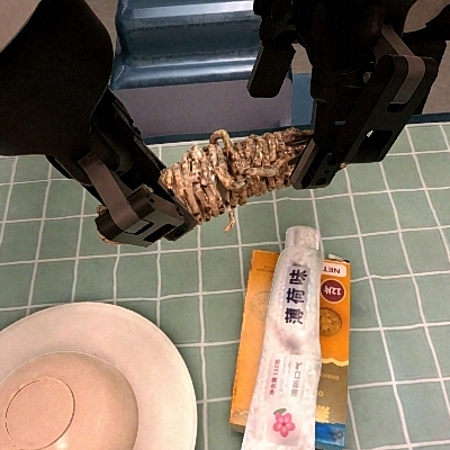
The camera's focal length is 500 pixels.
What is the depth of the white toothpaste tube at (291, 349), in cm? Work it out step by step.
True span ~ 4.5 cm
Opposite edges: (262, 347), (320, 351)
Span in the image = sqrt((320 - 262)**2 + (351 - 347)**2) = 58 px
Distance = focal length * true span / span in the image = 500 * 4.5 / 58 = 38.8 cm
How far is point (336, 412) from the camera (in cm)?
37.6
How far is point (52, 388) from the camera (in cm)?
35.8
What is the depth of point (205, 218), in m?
0.321
